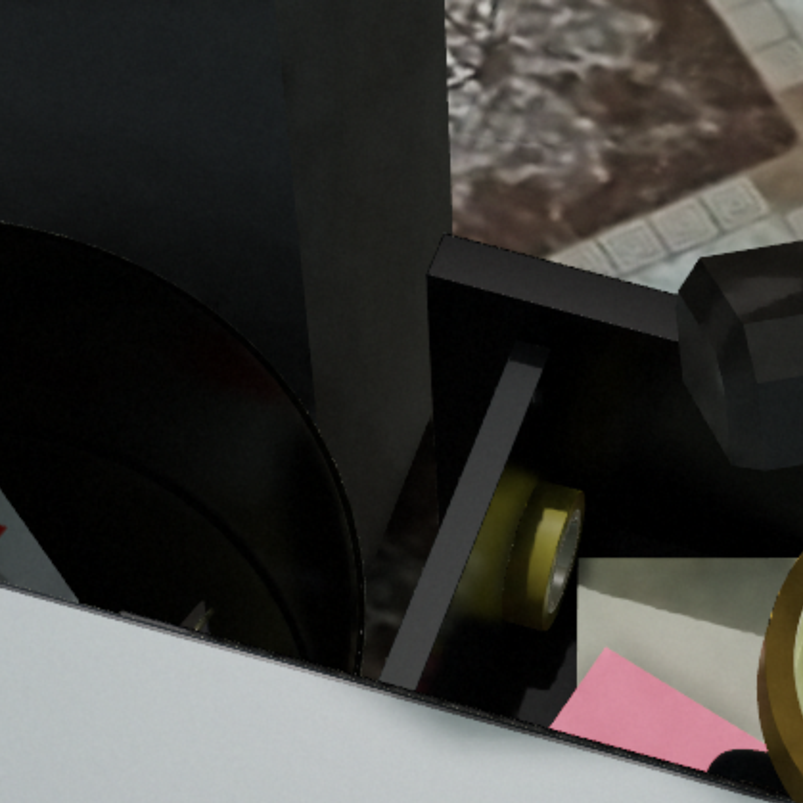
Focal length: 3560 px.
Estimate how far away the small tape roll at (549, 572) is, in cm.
107.3
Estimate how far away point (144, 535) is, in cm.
115.1
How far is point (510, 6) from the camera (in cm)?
146.2
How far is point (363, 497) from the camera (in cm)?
129.2
